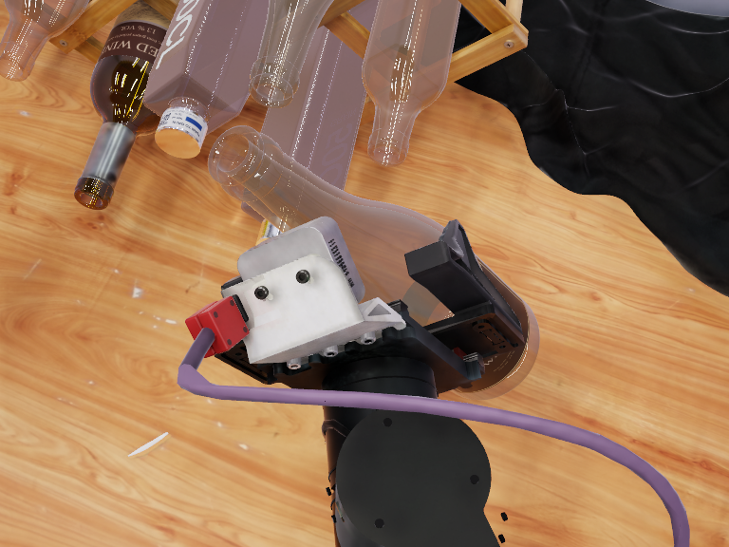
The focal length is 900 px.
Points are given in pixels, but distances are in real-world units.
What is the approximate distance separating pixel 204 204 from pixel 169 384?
17.4 centimetres

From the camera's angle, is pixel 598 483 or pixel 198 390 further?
pixel 598 483

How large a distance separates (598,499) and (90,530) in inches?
14.77

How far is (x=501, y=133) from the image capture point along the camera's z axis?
85.4 centimetres

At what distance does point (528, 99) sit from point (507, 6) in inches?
6.53

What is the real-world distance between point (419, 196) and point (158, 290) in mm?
244

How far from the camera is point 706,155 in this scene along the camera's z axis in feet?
2.717

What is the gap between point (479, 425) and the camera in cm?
70.3

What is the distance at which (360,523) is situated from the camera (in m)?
0.319

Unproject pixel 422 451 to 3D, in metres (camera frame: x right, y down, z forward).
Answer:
(0.022, 0.066, 0.333)

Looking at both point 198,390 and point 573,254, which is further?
point 573,254

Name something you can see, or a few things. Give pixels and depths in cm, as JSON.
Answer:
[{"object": "clear glass bottle", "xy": [410, 75], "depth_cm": 67.2}, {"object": "clear wine bottle", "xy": [280, 39], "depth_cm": 58.5}]

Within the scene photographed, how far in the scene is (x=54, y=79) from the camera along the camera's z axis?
877mm

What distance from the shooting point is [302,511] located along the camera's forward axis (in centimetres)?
66.6

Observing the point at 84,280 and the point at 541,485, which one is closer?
the point at 541,485

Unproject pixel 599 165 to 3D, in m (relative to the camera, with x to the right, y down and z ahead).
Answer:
(0.216, -0.099, 0.829)

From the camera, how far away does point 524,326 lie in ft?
1.939

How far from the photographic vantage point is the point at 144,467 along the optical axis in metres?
0.680
